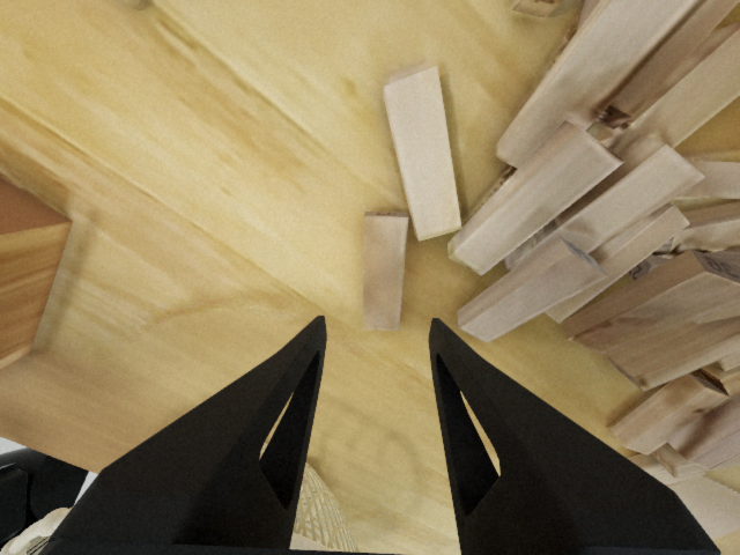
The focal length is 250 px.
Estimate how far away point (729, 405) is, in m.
0.157
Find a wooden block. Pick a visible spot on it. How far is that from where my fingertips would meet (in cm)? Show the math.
Where the fingertips would meet: pixel (378, 328), depth ~ 11.2 cm
Wooden block: pixel (645, 305), depth ~ 11.1 cm
Forward = object depth - fingertip depth = 11.1 - 11.2 = -0.1 cm
Right of the fingertips ~ 12.1 cm
Down from the fingertips ~ -1.0 cm
Total distance = sqrt(forward**2 + right**2 + down**2) = sqrt((-0.1)**2 + 12.1**2 + (-1.0)**2) = 12.1 cm
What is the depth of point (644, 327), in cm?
12.0
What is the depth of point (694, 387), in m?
0.159
